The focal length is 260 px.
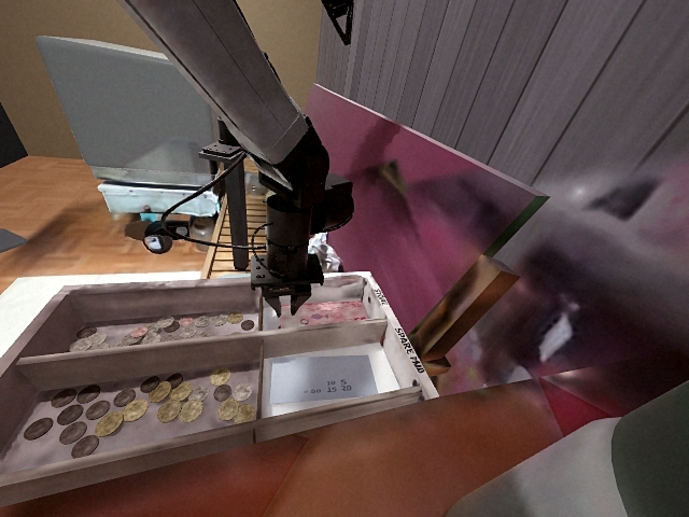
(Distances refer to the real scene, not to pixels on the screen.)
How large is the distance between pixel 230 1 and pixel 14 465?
446 mm

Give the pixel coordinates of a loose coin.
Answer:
[164,416]

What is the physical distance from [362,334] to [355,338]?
0.042ft

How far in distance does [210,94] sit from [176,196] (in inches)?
57.91

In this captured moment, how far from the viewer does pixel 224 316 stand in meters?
0.425

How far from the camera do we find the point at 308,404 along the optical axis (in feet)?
1.104

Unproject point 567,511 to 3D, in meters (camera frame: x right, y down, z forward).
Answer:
(0.072, 0.082, 0.083)

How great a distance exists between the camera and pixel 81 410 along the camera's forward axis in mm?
288

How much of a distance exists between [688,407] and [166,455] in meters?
0.346

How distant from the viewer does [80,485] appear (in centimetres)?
23.1

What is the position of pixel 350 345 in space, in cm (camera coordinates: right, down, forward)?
(1.0, 14.2, 41.9)

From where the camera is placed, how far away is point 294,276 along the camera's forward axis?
0.358m

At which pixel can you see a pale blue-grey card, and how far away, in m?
[340,376], 0.372 m

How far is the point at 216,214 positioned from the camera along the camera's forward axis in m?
1.554

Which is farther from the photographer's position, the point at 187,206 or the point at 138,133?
the point at 187,206

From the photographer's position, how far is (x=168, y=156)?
127.6 cm

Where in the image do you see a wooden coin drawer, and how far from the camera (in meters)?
(42,357), 0.280 meters

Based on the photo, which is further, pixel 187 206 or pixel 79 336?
pixel 187 206

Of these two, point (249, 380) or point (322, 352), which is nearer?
point (249, 380)

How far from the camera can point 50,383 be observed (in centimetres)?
29.6
